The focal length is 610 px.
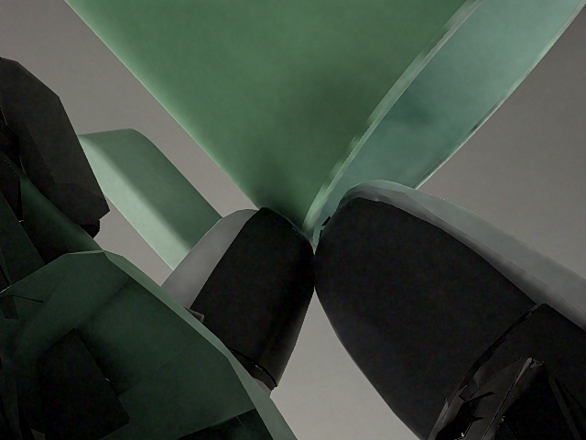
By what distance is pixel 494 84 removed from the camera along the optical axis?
14.7 centimetres

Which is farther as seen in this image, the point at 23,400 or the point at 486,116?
the point at 486,116

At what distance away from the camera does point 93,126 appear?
0.834ft

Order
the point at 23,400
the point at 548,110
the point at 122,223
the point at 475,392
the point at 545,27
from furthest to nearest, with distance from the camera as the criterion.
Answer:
the point at 122,223 → the point at 548,110 → the point at 545,27 → the point at 475,392 → the point at 23,400

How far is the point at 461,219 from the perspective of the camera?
0.278 feet

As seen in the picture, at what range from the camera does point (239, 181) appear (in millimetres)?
106

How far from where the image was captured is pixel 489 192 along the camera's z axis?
0.289 meters

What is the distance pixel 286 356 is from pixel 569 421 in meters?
0.040

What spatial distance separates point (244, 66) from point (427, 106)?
0.256 feet

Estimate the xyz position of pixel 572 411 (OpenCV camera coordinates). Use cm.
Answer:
(3.8, 2.6, 8.1)

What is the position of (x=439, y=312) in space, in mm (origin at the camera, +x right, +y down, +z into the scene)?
(19, 12, 77)

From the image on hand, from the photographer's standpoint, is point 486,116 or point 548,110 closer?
point 486,116

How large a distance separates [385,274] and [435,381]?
0.050ft

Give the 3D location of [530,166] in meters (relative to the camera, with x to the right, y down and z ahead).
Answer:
(0.108, -0.024, 0.274)

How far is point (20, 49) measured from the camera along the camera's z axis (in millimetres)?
223

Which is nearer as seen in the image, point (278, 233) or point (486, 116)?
point (278, 233)

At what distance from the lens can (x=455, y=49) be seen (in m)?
0.149

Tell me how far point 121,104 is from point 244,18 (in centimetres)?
17.3

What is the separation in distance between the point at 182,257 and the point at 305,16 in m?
0.079

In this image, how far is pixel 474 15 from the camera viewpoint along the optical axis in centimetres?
14.5

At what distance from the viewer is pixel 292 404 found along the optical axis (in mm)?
531

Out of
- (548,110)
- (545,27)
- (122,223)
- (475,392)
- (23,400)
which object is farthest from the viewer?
(122,223)

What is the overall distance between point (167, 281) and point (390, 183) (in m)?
0.037
